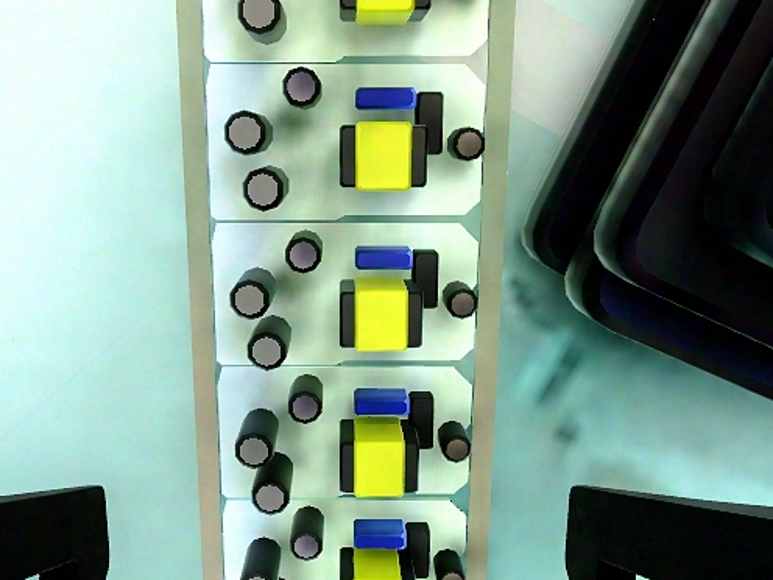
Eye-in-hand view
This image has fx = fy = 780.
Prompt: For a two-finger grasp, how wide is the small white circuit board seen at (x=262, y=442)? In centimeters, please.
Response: My estimate is 2.7 cm.

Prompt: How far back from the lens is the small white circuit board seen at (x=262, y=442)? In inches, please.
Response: 6.1 in or so.

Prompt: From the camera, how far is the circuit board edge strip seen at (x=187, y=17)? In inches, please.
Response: About 5.9 in.

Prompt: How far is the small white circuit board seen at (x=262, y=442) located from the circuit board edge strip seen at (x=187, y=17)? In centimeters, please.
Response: Straight line: 8.3 cm.

